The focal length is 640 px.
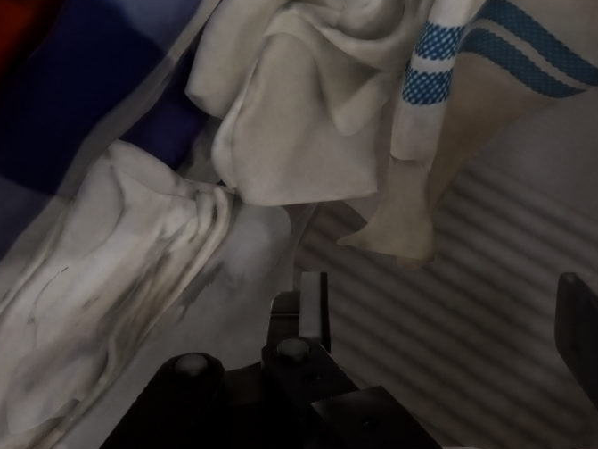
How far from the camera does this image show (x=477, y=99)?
0.262 metres

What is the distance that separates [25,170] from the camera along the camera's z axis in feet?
0.461

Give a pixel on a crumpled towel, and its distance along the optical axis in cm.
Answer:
[334,55], 23.4 cm

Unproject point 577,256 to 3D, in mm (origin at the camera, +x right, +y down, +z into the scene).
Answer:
(148, 17, 341)

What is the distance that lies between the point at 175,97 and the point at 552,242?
0.230 metres

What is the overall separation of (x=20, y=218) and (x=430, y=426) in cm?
26.4

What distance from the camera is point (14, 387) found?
7.13 inches

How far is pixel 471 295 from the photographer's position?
1.145ft

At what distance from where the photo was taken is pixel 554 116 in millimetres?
349

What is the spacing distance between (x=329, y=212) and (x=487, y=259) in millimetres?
91

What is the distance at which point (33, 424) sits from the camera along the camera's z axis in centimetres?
18.5

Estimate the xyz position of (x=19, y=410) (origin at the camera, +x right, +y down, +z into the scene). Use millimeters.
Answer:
(-80, 53, 183)

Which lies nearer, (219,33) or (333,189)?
(219,33)

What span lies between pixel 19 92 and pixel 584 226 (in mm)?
296

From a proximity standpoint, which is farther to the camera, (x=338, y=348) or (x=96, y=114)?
(x=338, y=348)

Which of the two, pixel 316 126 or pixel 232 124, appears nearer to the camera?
pixel 232 124

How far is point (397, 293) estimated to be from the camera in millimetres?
355

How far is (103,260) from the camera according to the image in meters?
0.177
